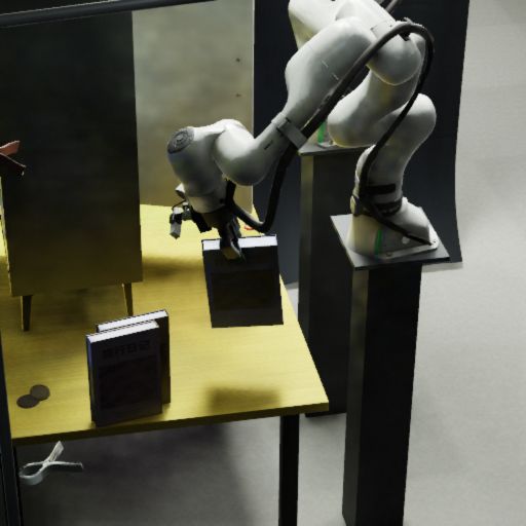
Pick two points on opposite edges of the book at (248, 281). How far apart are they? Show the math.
Actual size ≈ 16.7 cm
Edges: (206, 285), (280, 279)
Size in pixels = sqrt((280 - 206)^2 + (285 - 279)^2) = 74 px
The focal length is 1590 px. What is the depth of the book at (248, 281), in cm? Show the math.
Distance from the camera = focal length * actual size / size in pixels = 1590 * 16.7 / 74 = 358.8 cm
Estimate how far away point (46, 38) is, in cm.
346.5
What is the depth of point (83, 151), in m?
3.630
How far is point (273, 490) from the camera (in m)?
4.533
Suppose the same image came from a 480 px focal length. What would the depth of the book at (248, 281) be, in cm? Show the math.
Distance from the camera = focal length * actual size / size in pixels = 480 * 16.7 / 74 = 108.3 cm
